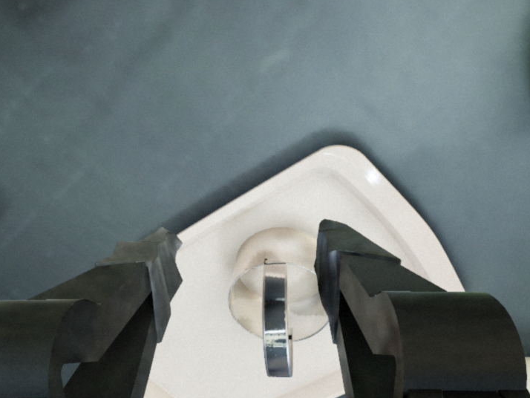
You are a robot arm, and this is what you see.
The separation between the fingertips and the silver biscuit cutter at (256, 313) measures 17.7 centimeters.
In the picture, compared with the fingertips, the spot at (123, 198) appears higher.
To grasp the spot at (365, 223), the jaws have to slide right.
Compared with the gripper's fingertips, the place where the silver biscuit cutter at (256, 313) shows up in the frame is lower.
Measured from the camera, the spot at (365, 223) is 32.2 centimeters away.
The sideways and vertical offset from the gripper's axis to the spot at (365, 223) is 5.8 centimeters to the right and 5.8 centimeters down.
